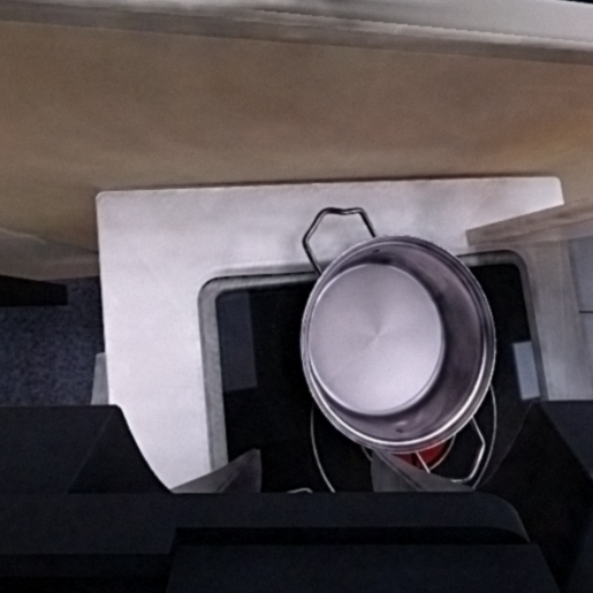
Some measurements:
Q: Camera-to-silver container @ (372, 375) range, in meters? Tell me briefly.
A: Depth: 0.234 m.
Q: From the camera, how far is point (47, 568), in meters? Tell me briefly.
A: Maybe 0.038 m.
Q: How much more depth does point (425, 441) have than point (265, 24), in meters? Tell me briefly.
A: Looks like 0.126 m.
